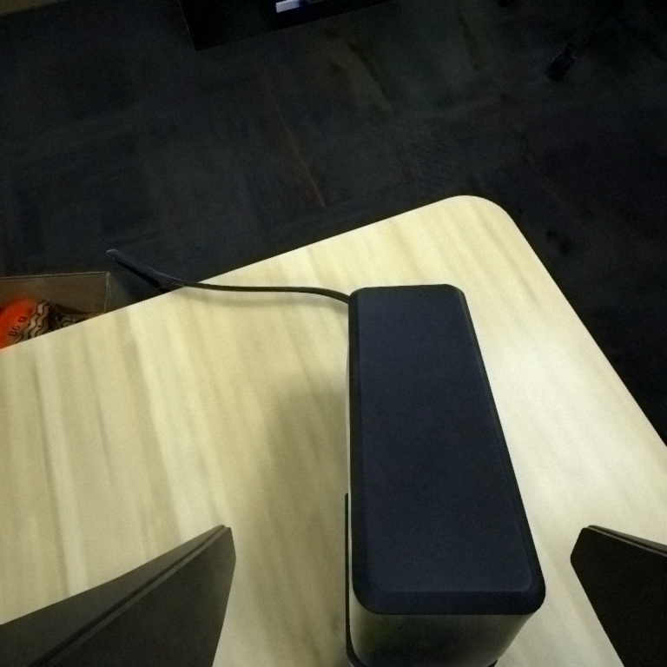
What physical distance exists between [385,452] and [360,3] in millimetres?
1850

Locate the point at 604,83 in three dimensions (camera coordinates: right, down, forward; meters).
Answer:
(0.843, -0.778, 1.386)

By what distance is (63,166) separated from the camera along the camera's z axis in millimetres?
1301

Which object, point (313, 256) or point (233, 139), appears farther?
point (233, 139)

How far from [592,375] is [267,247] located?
1084 millimetres

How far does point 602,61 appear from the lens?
4.670 feet

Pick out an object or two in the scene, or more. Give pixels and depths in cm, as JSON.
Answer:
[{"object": "black power adapter", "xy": [465, 606], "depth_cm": 6.7}]

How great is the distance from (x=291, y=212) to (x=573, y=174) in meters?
0.803

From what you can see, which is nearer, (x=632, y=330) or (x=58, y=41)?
(x=632, y=330)

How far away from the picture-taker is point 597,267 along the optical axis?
44.96 inches

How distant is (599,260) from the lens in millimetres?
1150

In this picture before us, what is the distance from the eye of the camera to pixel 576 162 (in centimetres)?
127.1

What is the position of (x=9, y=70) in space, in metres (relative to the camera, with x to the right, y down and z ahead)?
(-1.060, -0.861, 1.457)

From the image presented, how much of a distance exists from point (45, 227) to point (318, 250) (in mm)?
1325

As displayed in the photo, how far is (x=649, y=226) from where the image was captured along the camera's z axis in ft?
3.892

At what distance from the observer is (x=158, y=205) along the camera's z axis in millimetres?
1242

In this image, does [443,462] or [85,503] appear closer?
[443,462]

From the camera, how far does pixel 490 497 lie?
2.99 inches
